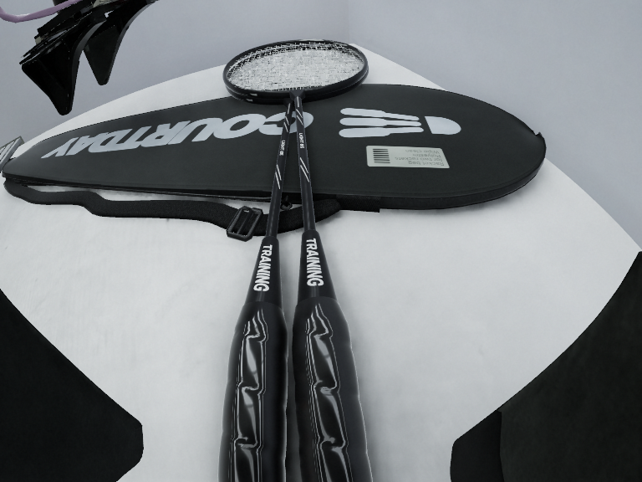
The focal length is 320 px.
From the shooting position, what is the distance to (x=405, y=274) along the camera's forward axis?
7.18 inches

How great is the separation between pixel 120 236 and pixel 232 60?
344mm

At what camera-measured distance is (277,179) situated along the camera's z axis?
0.726 ft

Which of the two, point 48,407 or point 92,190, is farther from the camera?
point 92,190

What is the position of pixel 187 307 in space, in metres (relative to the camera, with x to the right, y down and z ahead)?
(-0.078, 0.039, 0.172)

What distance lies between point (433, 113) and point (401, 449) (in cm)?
30.1

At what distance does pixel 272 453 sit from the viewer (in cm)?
10.2

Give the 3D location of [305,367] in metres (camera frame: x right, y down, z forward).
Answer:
(-0.006, 0.051, 0.121)

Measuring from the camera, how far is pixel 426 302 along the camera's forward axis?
0.17 metres

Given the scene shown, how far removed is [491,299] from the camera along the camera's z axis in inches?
6.56

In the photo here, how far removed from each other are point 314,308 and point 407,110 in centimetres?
25.4

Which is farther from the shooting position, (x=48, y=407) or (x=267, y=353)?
(x=267, y=353)

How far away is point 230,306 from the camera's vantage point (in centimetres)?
17.2

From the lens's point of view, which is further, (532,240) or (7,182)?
(7,182)

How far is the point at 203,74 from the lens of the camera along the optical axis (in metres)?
0.47

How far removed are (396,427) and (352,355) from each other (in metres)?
0.04

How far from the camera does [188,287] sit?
0.18 metres
